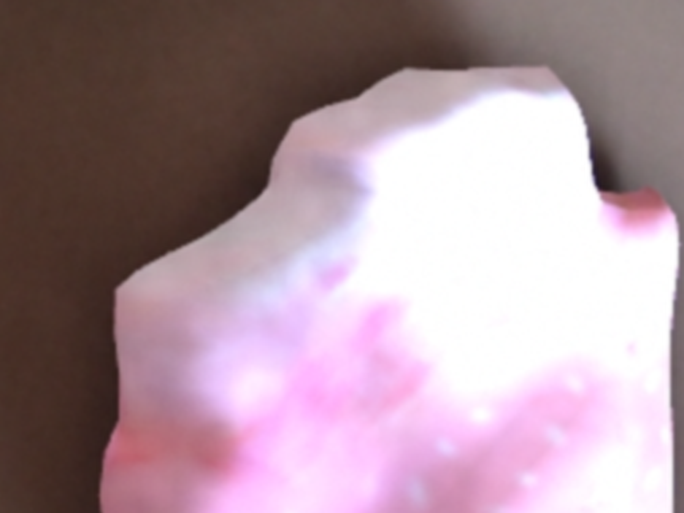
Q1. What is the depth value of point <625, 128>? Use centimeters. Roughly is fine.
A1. 23 centimeters or so.

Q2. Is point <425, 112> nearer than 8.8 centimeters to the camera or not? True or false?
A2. false

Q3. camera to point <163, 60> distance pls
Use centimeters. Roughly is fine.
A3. Its depth is about 23 centimeters.

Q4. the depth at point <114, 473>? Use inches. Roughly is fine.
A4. It's 8 inches away.

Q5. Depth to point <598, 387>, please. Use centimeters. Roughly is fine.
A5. It's 21 centimeters away.

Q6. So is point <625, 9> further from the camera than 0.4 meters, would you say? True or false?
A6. false

